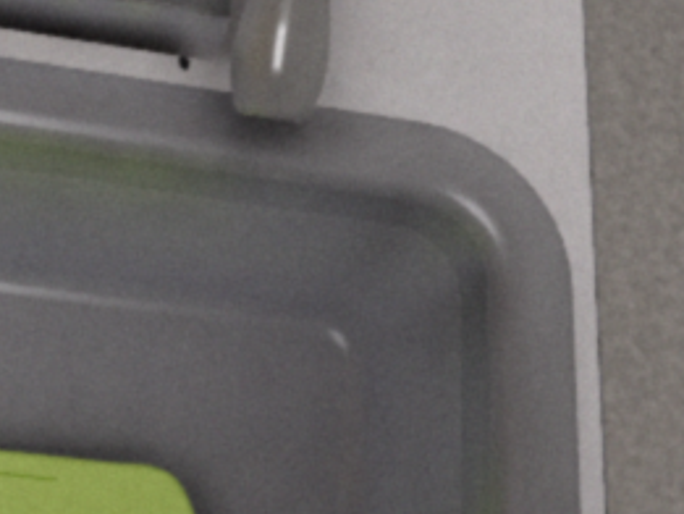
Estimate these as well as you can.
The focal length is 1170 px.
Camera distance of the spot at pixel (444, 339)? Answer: 23.6 cm
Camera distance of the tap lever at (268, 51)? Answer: 19.2 cm
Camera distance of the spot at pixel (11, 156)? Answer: 20.8 cm
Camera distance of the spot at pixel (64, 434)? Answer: 25.3 cm
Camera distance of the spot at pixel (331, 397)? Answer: 27.4 cm
